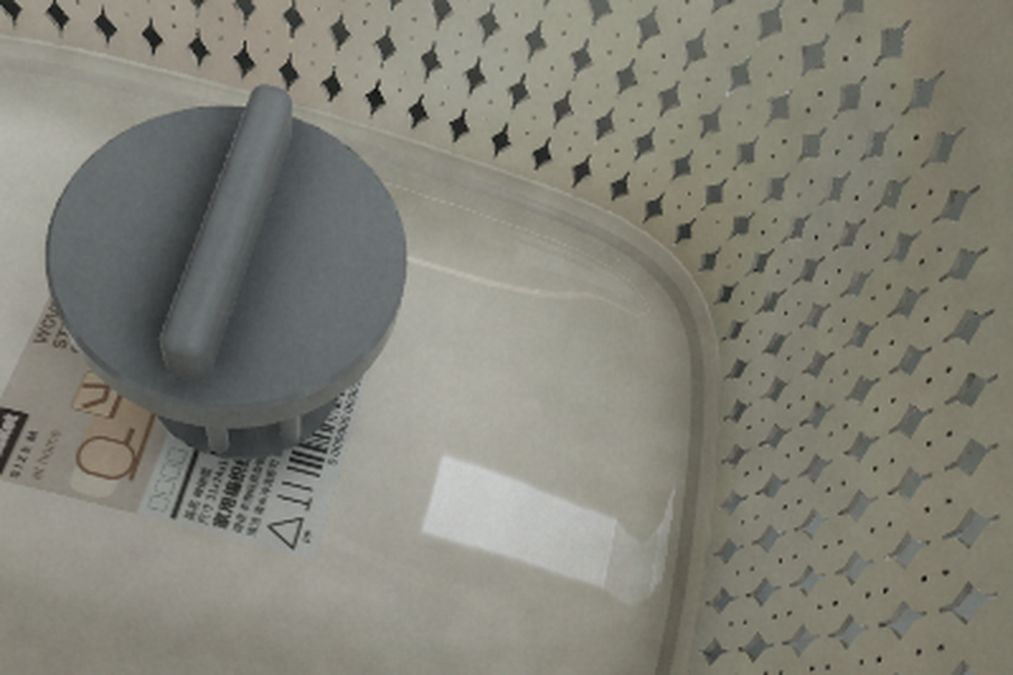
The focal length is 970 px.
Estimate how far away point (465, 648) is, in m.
0.225
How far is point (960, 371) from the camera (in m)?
0.173
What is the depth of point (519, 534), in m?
0.239
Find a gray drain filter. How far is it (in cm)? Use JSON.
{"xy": [267, 227], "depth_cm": 18.6}
